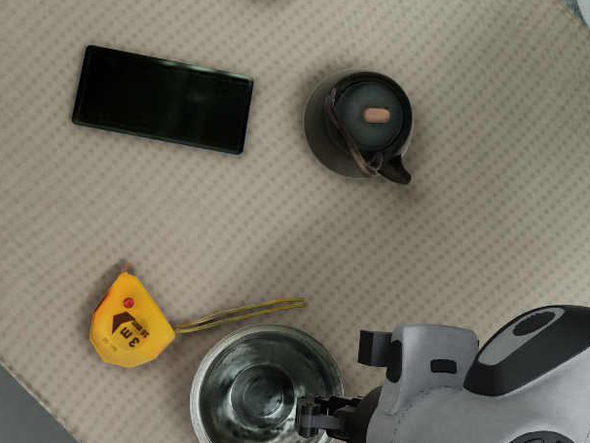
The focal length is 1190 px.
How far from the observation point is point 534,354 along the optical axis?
0.786 metres

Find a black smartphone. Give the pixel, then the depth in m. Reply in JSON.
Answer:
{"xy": [187, 104], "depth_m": 1.094}

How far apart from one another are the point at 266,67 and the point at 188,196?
0.140m

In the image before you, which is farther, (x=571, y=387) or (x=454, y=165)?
(x=454, y=165)

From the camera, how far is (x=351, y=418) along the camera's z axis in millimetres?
929

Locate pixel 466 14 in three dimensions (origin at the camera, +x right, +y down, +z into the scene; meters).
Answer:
(0.165, -0.199, 1.136)

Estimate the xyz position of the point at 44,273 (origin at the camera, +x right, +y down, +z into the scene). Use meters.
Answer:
(-0.224, 0.046, 1.083)

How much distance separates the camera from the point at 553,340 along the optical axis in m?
0.789

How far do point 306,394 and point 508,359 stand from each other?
29.7cm

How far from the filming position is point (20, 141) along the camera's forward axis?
1085 mm

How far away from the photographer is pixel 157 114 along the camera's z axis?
1091 mm

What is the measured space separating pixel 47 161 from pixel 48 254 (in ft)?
0.276

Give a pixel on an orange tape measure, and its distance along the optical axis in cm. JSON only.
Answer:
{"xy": [123, 312], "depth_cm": 106.0}

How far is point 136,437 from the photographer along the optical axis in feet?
3.568

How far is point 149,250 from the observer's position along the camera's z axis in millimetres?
1094

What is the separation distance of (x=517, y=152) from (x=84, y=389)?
0.461 meters

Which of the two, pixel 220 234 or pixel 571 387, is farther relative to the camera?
pixel 220 234

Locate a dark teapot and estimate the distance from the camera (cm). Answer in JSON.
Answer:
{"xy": [336, 150], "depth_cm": 106.0}

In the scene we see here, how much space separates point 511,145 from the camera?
1.137 meters

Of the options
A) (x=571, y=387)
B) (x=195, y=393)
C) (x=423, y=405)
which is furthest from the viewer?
(x=195, y=393)
